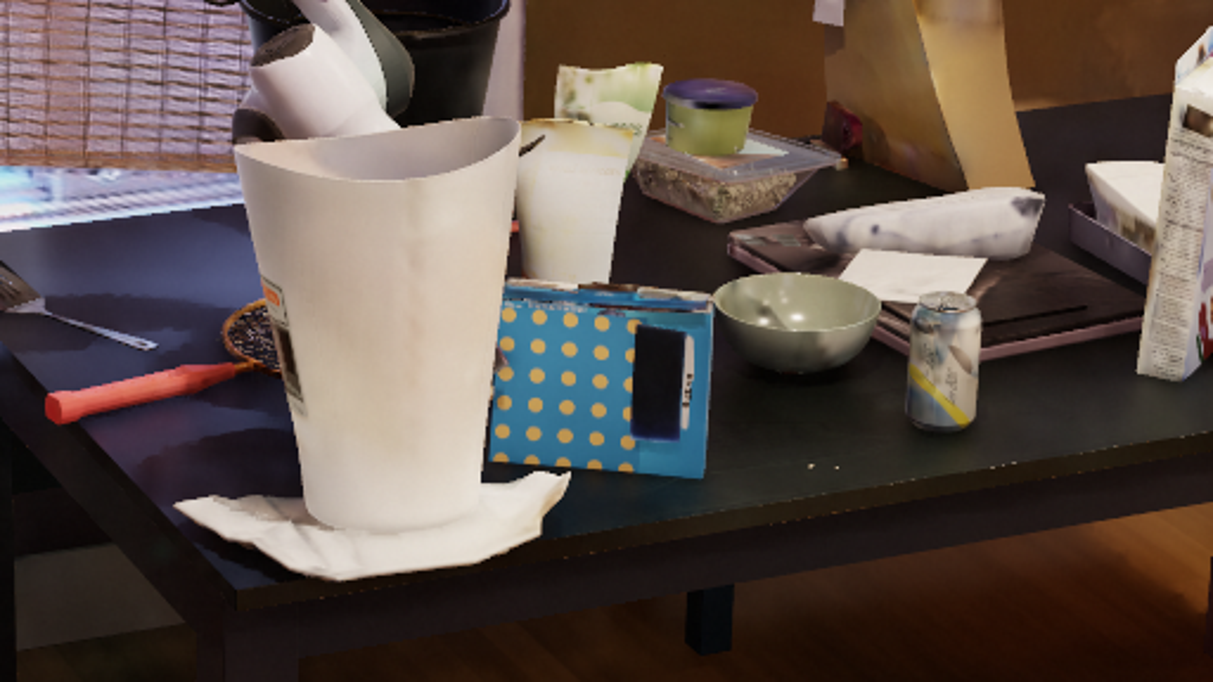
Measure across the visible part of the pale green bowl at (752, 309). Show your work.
Physical span ≈ 15.2 cm
Edge pixels: (718, 323), (875, 323)
Apparent span = 875 - 718 = 157 px
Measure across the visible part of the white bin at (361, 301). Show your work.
Physical span ≈ 36.1 cm
Edge pixels: (376, 132), (422, 529)
Apparent span = sqrt((422 - 376)^2 + (529 - 132)^2) = 400 px
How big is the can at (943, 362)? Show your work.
Physical span ≈ 13.3 cm
Edge pixels: (939, 433), (948, 291)
Apparent span = sqrt((948 - 939)^2 + (433 - 291)^2) = 142 px
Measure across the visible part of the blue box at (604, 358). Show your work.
Physical span ≈ 16.9 cm
Edge pixels: (596, 468), (610, 284)
Apparent span = sqrt((610 - 596)^2 + (468 - 284)^2) = 185 px
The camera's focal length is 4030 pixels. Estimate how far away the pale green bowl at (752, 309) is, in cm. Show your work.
Depth = focal length * physical span / apparent span = 4030 * 15.2 / 157 = 390.2 cm
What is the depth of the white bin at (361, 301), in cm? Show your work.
Depth = focal length * physical span / apparent span = 4030 * 36.1 / 400 = 363.7 cm
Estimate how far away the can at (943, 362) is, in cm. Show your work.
Depth = focal length * physical span / apparent span = 4030 * 13.3 / 142 = 377.5 cm
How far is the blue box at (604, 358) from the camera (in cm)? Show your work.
Depth = focal length * physical span / apparent span = 4030 * 16.9 / 185 = 368.1 cm
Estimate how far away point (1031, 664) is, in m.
5.095
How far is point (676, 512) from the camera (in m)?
3.581
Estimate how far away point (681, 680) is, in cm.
501.7
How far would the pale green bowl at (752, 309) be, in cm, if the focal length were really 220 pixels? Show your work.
Depth = focal length * physical span / apparent span = 220 * 15.2 / 157 = 21.3 cm
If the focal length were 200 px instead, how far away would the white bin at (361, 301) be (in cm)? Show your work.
Depth = focal length * physical span / apparent span = 200 * 36.1 / 400 = 18.1 cm
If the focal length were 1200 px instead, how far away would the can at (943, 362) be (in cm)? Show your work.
Depth = focal length * physical span / apparent span = 1200 * 13.3 / 142 = 112.4 cm
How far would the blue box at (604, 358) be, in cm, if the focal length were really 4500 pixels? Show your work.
Depth = focal length * physical span / apparent span = 4500 * 16.9 / 185 = 411.1 cm
